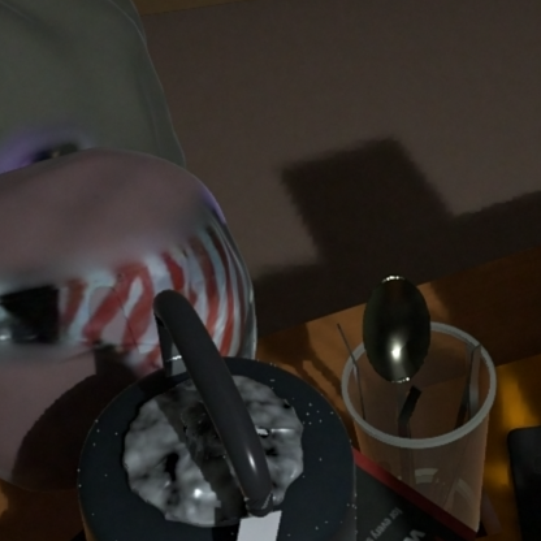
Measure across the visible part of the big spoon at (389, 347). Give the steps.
Real size ≈ 4.4 cm
Edge pixels: (364, 347), (429, 347)
Apparent size = 429 - 364 = 65 px
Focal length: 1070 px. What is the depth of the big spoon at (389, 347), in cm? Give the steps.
Depth = focal length * real size / apparent size = 1070 * 4.4 / 65 = 72.4 cm
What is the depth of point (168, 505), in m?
0.533
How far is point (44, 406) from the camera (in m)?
0.697
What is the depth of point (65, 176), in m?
0.712
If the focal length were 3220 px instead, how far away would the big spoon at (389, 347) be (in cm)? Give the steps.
Depth = focal length * real size / apparent size = 3220 * 4.4 / 65 = 218.0 cm
